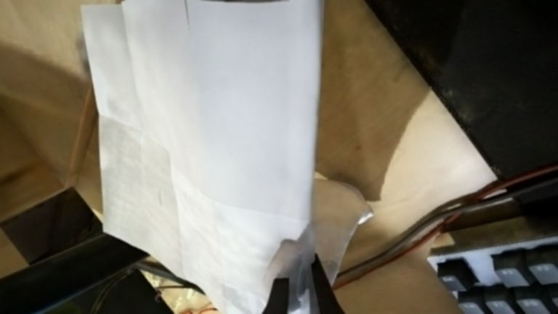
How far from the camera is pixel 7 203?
67.3 cm

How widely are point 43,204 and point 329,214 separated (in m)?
1.747

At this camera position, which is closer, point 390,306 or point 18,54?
point 390,306

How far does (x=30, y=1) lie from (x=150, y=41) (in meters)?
0.432

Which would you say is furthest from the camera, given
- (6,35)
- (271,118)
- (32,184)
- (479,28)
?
(32,184)

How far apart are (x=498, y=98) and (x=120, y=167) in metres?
0.213

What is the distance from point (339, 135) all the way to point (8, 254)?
129.4cm

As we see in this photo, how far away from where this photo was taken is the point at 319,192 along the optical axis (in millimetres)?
285

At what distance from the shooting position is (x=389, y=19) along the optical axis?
0.740 ft

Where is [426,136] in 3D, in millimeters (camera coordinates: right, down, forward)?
(99, -14, 251)

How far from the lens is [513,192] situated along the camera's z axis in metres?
0.226

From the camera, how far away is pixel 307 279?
0.484 ft

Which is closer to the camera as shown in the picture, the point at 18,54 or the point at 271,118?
the point at 271,118

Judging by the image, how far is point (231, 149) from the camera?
12.8cm

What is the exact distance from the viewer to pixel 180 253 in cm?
19.4

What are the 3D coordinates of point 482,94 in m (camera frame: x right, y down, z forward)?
(0.115, -0.036, 0.214)

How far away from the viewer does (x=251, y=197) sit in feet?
0.440
